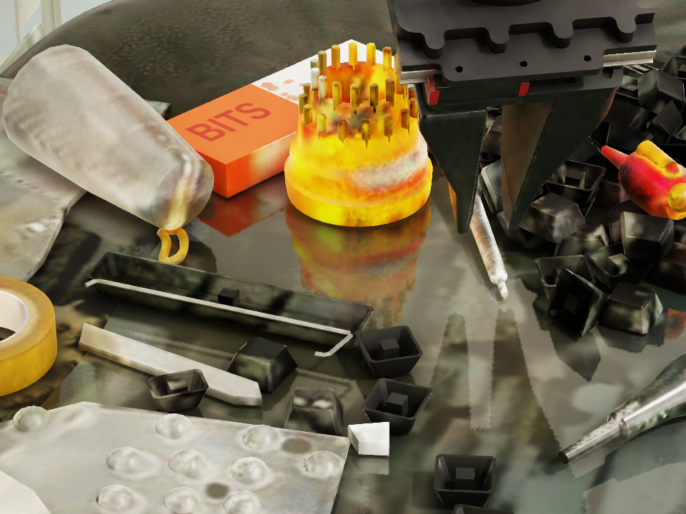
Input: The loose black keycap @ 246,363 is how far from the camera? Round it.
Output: ~78 cm
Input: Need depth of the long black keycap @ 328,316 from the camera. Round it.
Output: ~81 cm
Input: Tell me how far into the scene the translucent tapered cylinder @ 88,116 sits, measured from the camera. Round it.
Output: ~86 cm
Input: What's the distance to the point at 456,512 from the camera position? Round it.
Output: ~72 cm
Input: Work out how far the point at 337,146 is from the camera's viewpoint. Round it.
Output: ~85 cm
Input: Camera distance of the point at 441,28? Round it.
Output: ~75 cm
